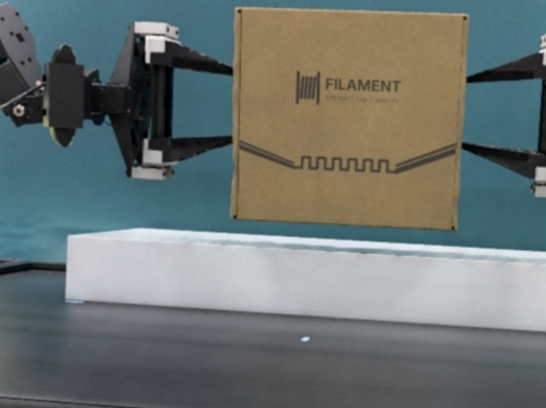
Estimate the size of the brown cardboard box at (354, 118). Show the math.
Actual size: about 21.4 cm
Opposite edges: (233, 114), (463, 122)
Size in the image = sqrt((463 - 233)^2 + (122 - 114)^2) = 230 px
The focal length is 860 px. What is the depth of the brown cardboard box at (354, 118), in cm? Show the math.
Depth = focal length * actual size / size in the image = 860 * 21.4 / 230 = 80.0 cm
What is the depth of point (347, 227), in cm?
112.5
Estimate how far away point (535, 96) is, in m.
1.096
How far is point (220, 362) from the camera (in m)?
0.609
